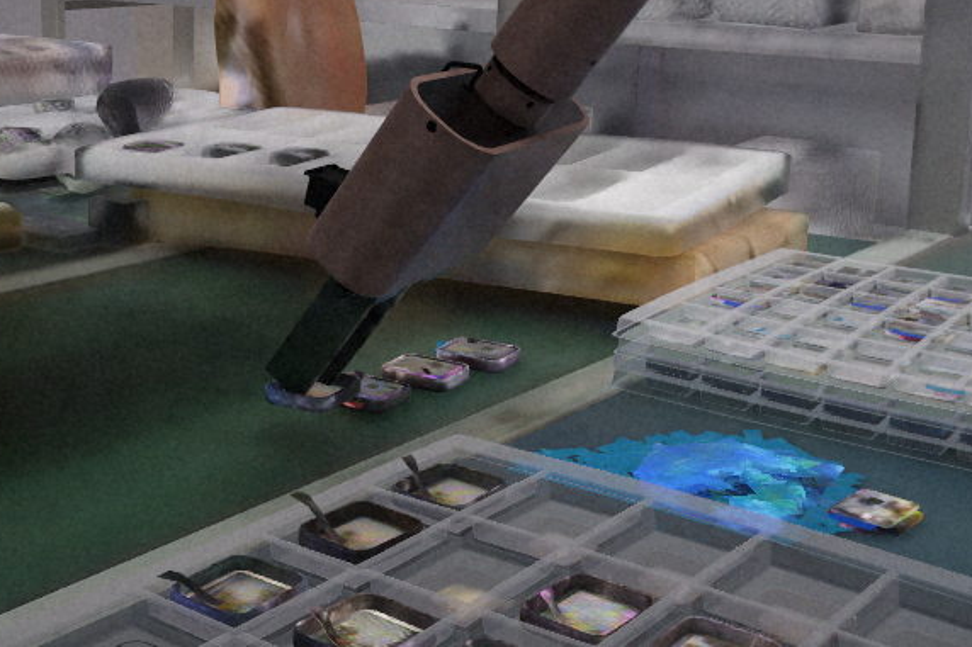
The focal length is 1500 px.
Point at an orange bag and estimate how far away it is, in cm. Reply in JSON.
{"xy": [277, 61], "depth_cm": 159.3}
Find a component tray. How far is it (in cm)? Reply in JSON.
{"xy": [683, 320], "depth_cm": 93.0}
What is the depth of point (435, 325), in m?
1.041
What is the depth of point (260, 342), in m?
0.990
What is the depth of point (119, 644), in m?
0.561
